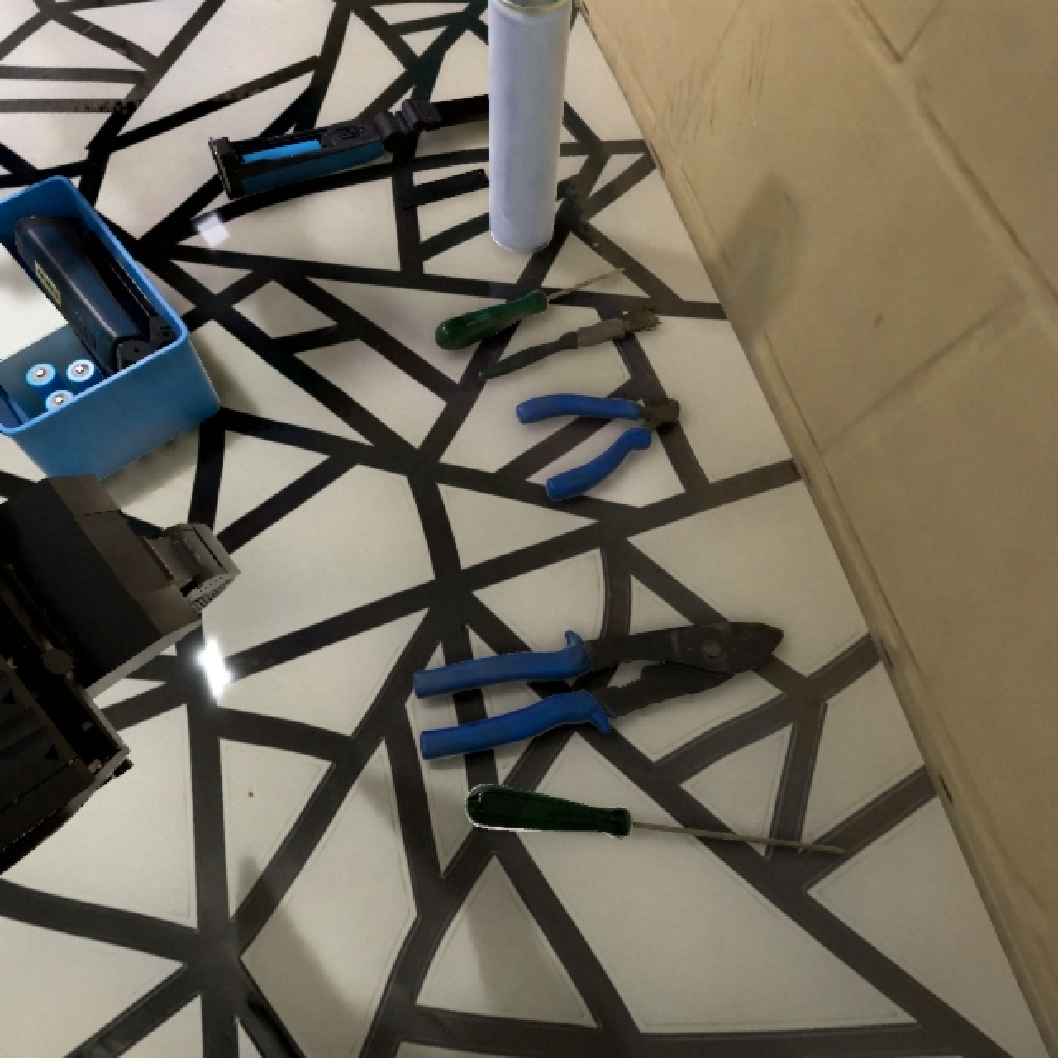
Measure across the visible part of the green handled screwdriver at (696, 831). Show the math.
Actual size ≈ 22.7 cm
Edges: (464, 802), (844, 850)
Size in the image = √((844 − 464)² + (850 − 802)²) = 383 px
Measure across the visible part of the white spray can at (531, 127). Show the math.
Actual size ≈ 5.2 cm
Edges: (489, 127), (561, 127)
Size in the image = 561 − 489 = 72 px
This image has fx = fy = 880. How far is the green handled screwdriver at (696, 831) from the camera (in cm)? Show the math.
Depth = focal length × actual size ÷ size in the image = 880 × 22.7 ÷ 383 = 52.2 cm
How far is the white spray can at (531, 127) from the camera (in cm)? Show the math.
Depth = focal length × actual size ÷ size in the image = 880 × 5.2 ÷ 72 = 63.6 cm
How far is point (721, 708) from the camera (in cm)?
56.3
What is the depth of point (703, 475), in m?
0.64
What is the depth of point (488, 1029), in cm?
48.0
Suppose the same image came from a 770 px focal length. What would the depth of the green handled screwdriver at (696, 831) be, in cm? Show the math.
Depth = focal length × actual size ÷ size in the image = 770 × 22.7 ÷ 383 = 45.6 cm
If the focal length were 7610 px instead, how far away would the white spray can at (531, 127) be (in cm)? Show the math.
Depth = focal length × actual size ÷ size in the image = 7610 × 5.2 ÷ 72 = 549.6 cm
